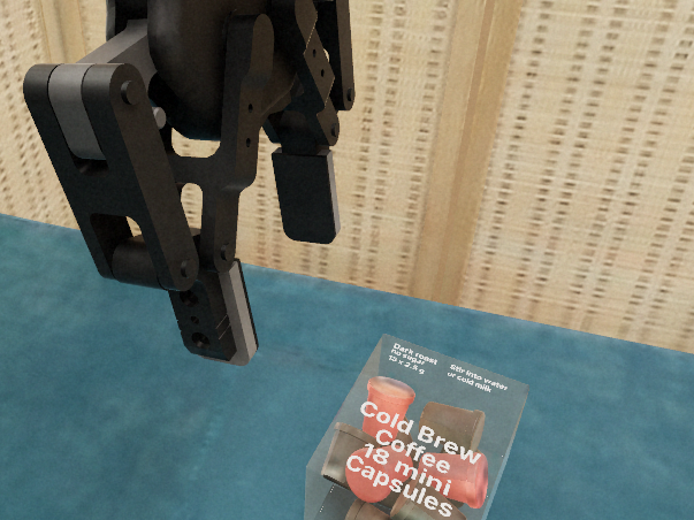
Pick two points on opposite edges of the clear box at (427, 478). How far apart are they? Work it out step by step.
Physical span ≈ 8.8 cm
Edges: (321, 440), (492, 502)
Span in pixels = √((492 − 321)² + (502 − 440)²) = 182 px
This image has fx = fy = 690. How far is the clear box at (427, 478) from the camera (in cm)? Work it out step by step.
Distance from the camera = focal length × physical span ÷ span in pixels = 690 × 8.8 ÷ 182 = 33.4 cm
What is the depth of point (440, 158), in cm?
76.5
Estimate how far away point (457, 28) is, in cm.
68.1
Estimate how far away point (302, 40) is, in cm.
20.4
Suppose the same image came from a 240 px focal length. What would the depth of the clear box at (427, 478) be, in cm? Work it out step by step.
Distance from the camera = focal length × physical span ÷ span in pixels = 240 × 8.8 ÷ 182 = 11.6 cm
